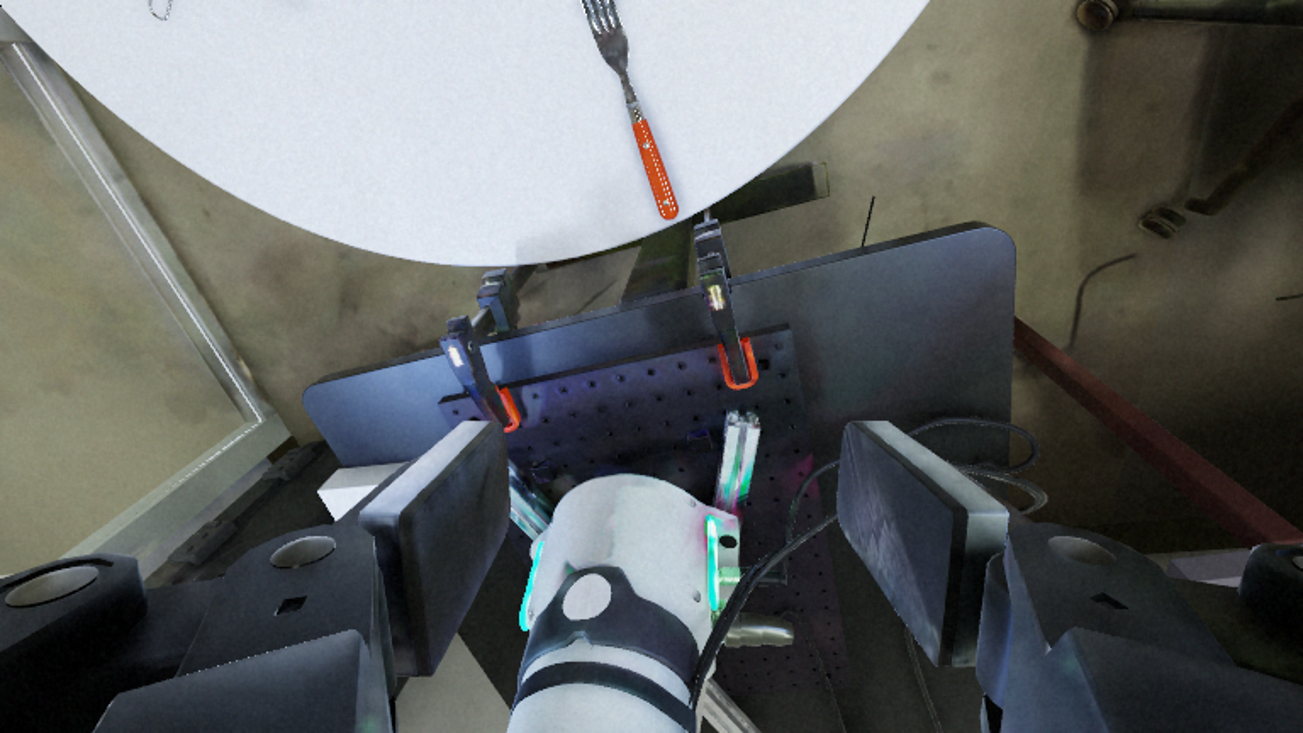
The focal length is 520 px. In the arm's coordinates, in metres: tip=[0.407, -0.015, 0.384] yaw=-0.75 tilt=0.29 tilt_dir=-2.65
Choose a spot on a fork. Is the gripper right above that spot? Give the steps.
Fork: at (613, 38)
Spot straight below the gripper: (701, 168)
Error right in the image ≈ -0.076 m
Error up in the image ≈ 0.097 m
Image right, in the arm's axes = (cos(yaw), sin(yaw)) = (cos(-0.75), sin(-0.75)) = (0.732, -0.682)
Image up, in the arm's axes = (-sin(yaw), cos(yaw)) = (0.682, 0.732)
Move = error right · image right + error up · image up = -0.076 · (0.732, -0.682) + 0.097 · (0.682, 0.732) = (0.011, 0.123) m
Goal = tip + move = (0.407, -0.015) + (0.011, 0.123) = (0.418, 0.108) m
Length of the move = √(0.011² + 0.123²) = 0.123 m
Lined up (within 0.02 m)? 0.123 ≥ 0.02, so no
